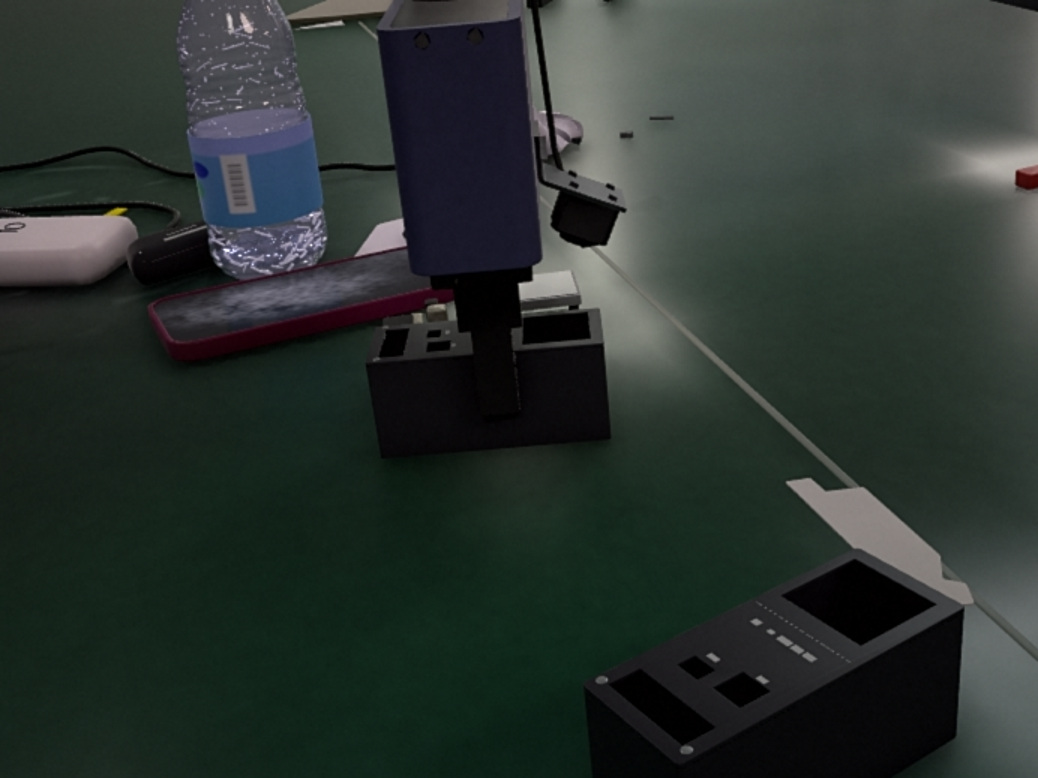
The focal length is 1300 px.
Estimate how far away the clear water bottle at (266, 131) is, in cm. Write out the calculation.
Real size ≈ 6.9 cm
Endpoints: (189, 144), (311, 125)
Size in the image = √((311 − 189)² + (144 − 125)²) = 123 px
Depth = focal length × real size / size in the image = 1300 × 6.9 / 123 = 72.9 cm
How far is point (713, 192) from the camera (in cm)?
84.0
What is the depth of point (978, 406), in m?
0.538
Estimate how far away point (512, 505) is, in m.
0.496
